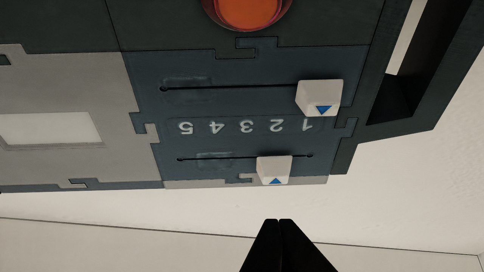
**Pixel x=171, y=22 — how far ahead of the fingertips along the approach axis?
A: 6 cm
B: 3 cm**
A: 6 cm

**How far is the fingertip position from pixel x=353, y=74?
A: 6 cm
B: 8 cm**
B: 8 cm

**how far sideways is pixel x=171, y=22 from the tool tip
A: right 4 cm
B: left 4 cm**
B: left 4 cm

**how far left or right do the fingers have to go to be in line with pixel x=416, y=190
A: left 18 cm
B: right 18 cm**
B: right 18 cm

